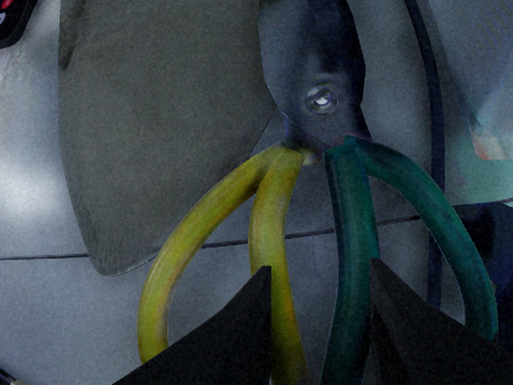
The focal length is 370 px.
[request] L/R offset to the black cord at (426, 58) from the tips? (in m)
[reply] Close to 0.048 m to the right.
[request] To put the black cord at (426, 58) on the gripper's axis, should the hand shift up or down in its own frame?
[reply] It's up.
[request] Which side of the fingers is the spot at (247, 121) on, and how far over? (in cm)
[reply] 3.0 cm to the left, approximately.
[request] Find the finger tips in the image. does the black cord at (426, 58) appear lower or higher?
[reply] The black cord at (426, 58) is higher in the image.
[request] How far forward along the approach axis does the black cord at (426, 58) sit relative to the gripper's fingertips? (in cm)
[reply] Looks like 7.4 cm.
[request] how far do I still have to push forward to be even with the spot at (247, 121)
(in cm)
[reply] That'd be 5.8 cm.
